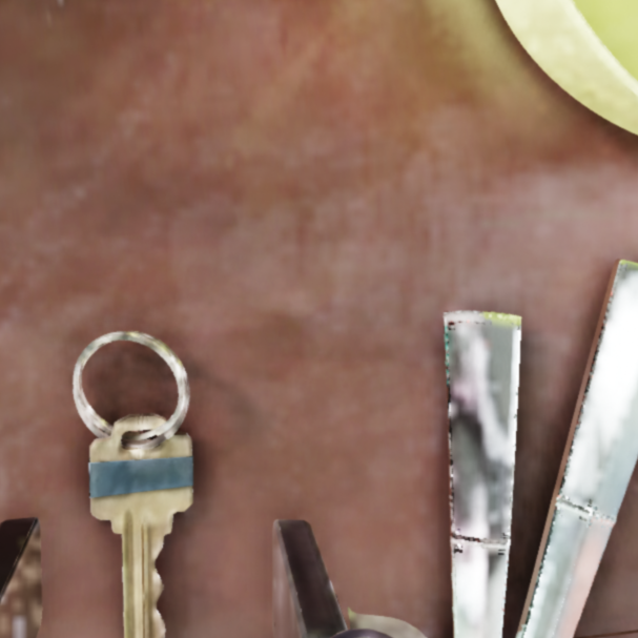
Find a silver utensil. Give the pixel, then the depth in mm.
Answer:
[476,491], 163 mm

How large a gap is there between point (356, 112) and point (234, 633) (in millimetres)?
112

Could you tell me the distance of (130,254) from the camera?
5.88 inches

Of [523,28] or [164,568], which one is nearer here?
[523,28]

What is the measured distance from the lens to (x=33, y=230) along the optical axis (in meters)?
0.14

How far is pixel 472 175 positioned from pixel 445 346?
0.04m

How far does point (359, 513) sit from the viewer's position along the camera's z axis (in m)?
0.17

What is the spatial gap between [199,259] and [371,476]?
0.06 m

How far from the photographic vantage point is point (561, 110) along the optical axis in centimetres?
15.8

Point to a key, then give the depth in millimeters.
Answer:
(147, 507), 155 millimeters

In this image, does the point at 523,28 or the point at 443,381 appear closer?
the point at 523,28

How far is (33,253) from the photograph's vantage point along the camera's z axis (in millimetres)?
146

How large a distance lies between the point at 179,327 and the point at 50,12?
0.234 ft

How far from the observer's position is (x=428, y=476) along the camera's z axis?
0.552ft

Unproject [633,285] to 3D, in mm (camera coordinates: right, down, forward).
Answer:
(62, -8, 163)

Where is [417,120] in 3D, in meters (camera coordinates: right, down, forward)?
(0.020, -0.042, 0.154)

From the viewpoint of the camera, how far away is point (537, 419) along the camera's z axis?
17.0cm

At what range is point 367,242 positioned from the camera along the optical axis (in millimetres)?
157
